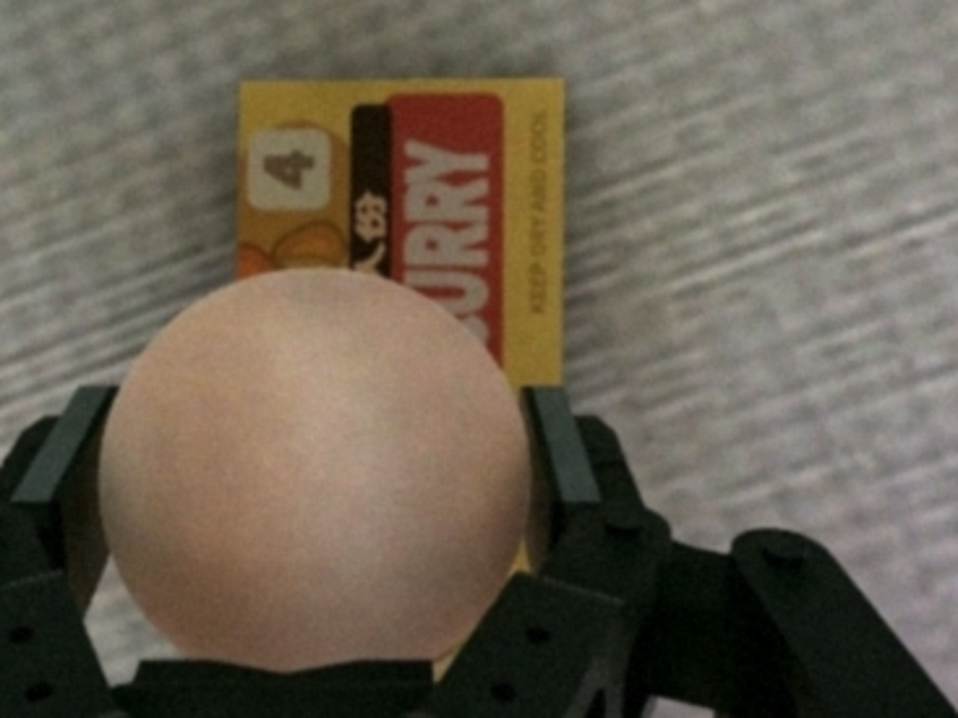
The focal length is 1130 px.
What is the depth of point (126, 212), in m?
0.266
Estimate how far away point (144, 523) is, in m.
0.147
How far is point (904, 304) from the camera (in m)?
0.241
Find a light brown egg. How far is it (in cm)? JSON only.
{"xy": [392, 518], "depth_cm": 14.2}
